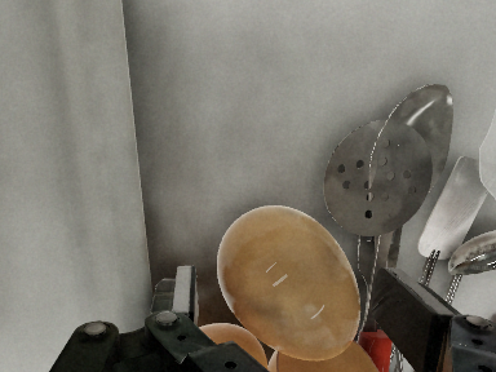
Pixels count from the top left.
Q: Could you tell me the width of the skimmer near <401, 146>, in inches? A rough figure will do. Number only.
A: 2
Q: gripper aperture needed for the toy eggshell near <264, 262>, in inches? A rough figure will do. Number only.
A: 2
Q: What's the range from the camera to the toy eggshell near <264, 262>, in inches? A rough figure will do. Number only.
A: 5
